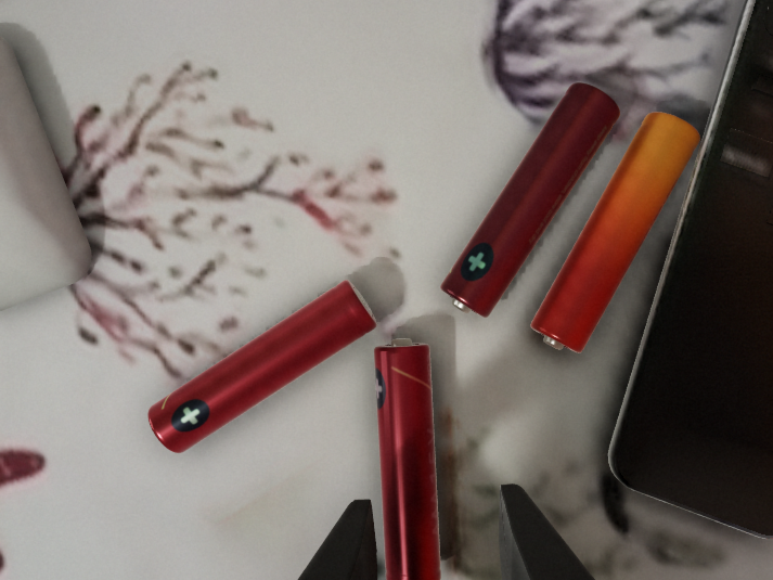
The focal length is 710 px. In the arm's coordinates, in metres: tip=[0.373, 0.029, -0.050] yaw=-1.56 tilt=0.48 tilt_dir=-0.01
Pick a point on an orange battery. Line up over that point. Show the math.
Orange battery: at (628, 188)
Where the gripper would land: (435, 502)
Error right in the picture ≈ 0.036 m
Error up in the picture ≈ 0.054 m
Picture right, in the arm's axes = (cos(yaw), sin(yaw)) = (cos(-1.56), sin(-1.56)) = (0.011, -1.000)
Picture up, in the arm's axes = (-sin(yaw), cos(yaw)) = (1.000, 0.011)
Move = error right × picture right + error up × picture up = 0.036 × (0.011, -1.000) + 0.054 × (1.000, 0.011) = (0.054, -0.035) m
New position = tip + move = (0.373, 0.029) + (0.054, -0.035) = (0.427, -0.006) m
Distance to move = √(0.054² + (-0.035)²) = 0.064 m
Lined up before the move (within 0.02 m)? 0.064 ≥ 0.02, so no
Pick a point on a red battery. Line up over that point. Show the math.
Red battery: at (398, 507)
Where the gripper would land: (435, 502)
Error right in the picture ≈ -0.006 m
Error up in the picture ≈ 0.000 m
Picture right, in the arm's axes = (cos(yaw), sin(yaw)) = (cos(-1.56), sin(-1.56)) = (0.011, -1.000)
Picture up, in the arm's axes = (-sin(yaw), cos(yaw)) = (1.000, 0.011)
Move = error right × picture right + error up × picture up = -0.006 × (0.011, -1.000) + 0.000 × (1.000, 0.011) = (0.000, 0.006) m
New position = tip + move = (0.373, 0.029) + (0.000, 0.006) = (0.373, 0.035) m
Distance to move = √(0.000² + 0.006²) = 0.006 m
Lined up before the move (within 0.02 m)? 0.006 < 0.02, so yes
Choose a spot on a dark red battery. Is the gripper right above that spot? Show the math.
Dark red battery: at (497, 265)
Where the gripper would land: (435, 502)
Error right in the picture ≈ 0.012 m
Error up in the picture ≈ 0.041 m
Picture right, in the arm's axes = (cos(yaw), sin(yaw)) = (cos(-1.56), sin(-1.56)) = (0.011, -1.000)
Picture up, in the arm's axes = (-sin(yaw), cos(yaw)) = (1.000, 0.011)
Move = error right × picture right + error up × picture up = 0.012 × (0.011, -1.000) + 0.041 × (1.000, 0.011) = (0.041, -0.012) m
New position = tip + move = (0.373, 0.029) + (0.041, -0.012) = (0.414, 0.017) m
Distance to move = √(0.041² + (-0.012)²) = 0.043 m
Lined up (within 0.02 m)? 0.043 ≥ 0.02, so no
